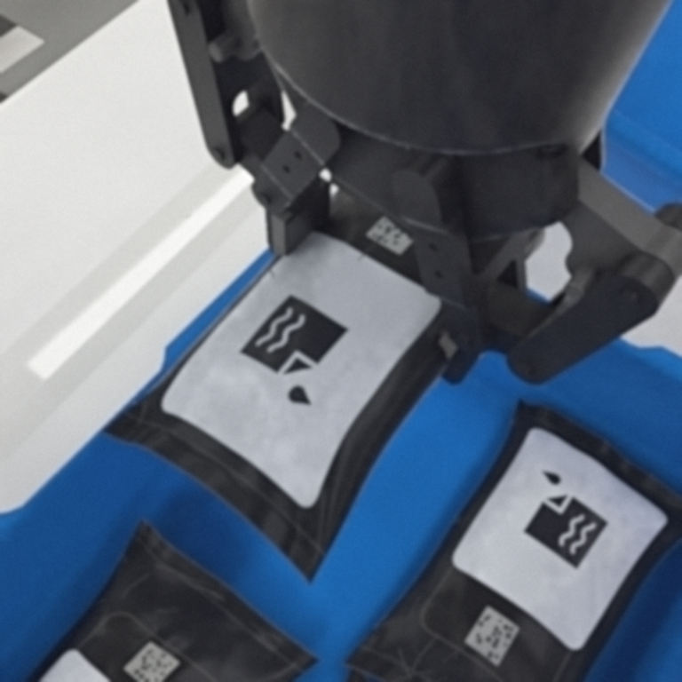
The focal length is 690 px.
Input: How do the black package at column 351, row 333 and the spot at pixel column 133, row 545 compare, which is closer to the camera?
(a) the spot at pixel column 133, row 545
(b) the black package at column 351, row 333
Output: (b) the black package at column 351, row 333
Input: Looking at this photo, what's the depth of the spot at pixel column 553, row 428?
(a) 1060 millimeters
(b) 572 millimeters
(c) 309 millimeters
Output: (c) 309 millimeters
Input: distance from camera to the spot at pixel column 160, row 108?
(a) 255 millimeters
(b) 474 millimeters
Output: (b) 474 millimeters
Input: depth of the spot at pixel column 1, row 541
(a) 62 millimeters
(b) 31 millimeters
(c) 250 millimeters
(d) 125 millimeters
Output: (c) 250 millimeters
Input: Range to the spot at pixel column 384, row 515?
(a) 313 millimeters
(b) 1039 millimeters
(c) 570 millimeters
(d) 1893 millimeters
Output: (a) 313 millimeters
Input: Of the two, the spot at pixel column 146, row 470 and the spot at pixel column 172, row 244, which one is farther back?
(a) the spot at pixel column 146, row 470
(b) the spot at pixel column 172, row 244
Output: (b) the spot at pixel column 172, row 244
Input: Next, the distance between the spot at pixel column 146, row 470 and the black package at column 351, row 333.
(a) 215 millimeters
(b) 138 millimeters
Output: (b) 138 millimeters
